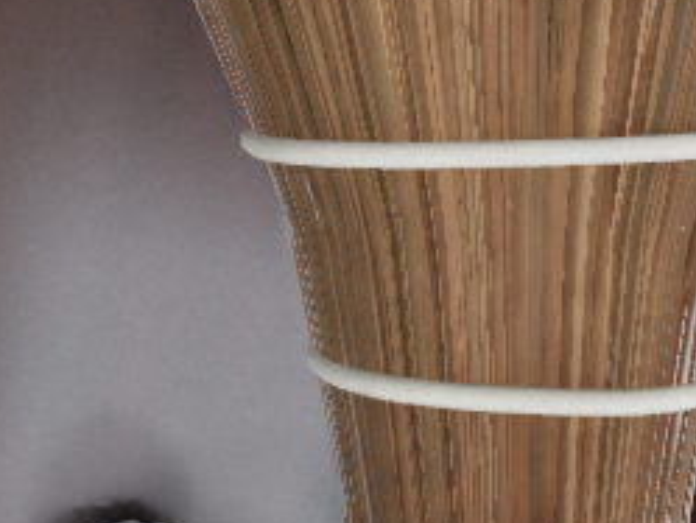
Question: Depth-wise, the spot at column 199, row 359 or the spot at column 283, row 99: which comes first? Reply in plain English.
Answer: Pretty sure it's the spot at column 283, row 99.

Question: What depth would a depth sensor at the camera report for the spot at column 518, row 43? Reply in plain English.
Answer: 7.6 cm.

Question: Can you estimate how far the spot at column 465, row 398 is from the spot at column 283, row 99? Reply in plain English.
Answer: Straight line: 2.2 cm.

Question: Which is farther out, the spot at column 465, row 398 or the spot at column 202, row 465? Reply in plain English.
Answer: The spot at column 202, row 465 is the farther one.

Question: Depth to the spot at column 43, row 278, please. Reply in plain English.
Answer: Somewhere near 28.3 cm.

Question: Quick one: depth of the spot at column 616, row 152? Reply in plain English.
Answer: Maybe 7.6 cm.

